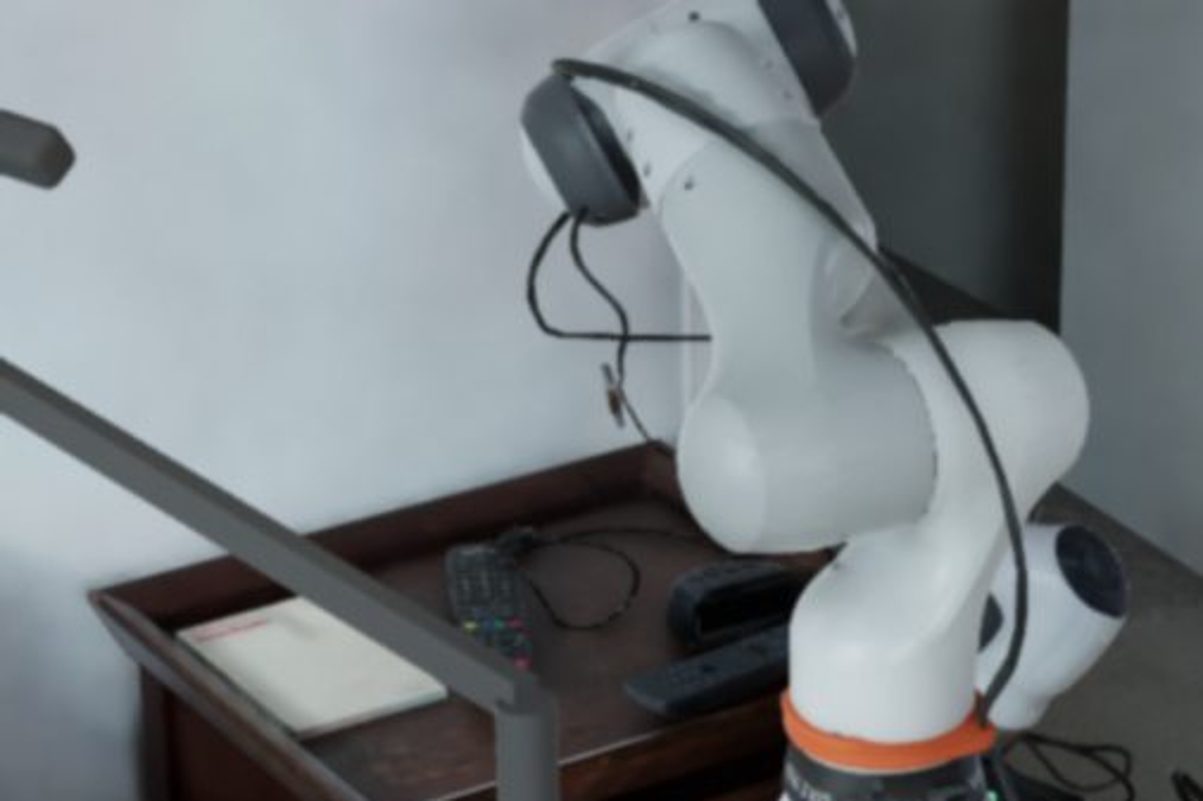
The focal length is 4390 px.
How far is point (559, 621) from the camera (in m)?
3.281
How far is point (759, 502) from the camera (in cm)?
246.1
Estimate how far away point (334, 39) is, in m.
3.268
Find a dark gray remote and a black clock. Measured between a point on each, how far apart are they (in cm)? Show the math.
Dark gray remote: pixel (745, 661), depth: about 318.2 cm
Black clock: pixel (707, 597), depth: about 323.7 cm
Offset across the image: about 5.3 cm
Depth offset = 323.7 - 318.2 = 5.5 cm
Distance = sqrt(offset across the image^2 + depth offset^2) = sqrt(5.3^2 + 5.5^2) = 7.6 cm
